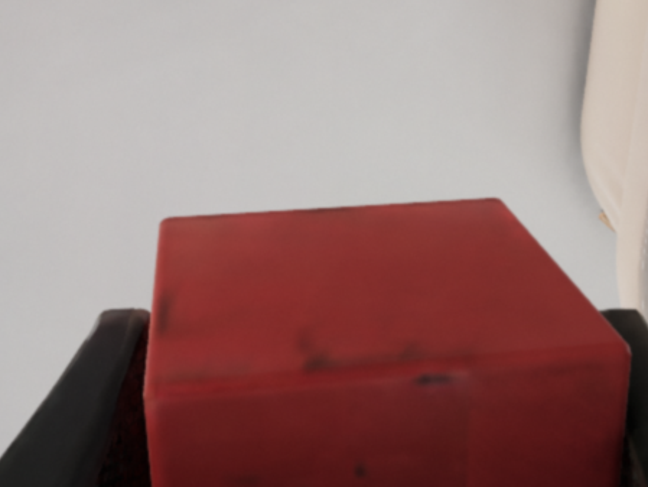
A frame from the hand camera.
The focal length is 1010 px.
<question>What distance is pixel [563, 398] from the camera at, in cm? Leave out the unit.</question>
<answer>10.3</answer>
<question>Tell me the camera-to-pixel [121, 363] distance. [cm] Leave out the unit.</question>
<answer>11.9</answer>
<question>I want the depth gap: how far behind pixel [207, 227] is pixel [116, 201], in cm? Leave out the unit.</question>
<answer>21.5</answer>
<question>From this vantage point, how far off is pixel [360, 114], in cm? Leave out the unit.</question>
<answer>34.1</answer>
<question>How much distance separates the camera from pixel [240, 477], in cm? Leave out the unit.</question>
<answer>10.2</answer>
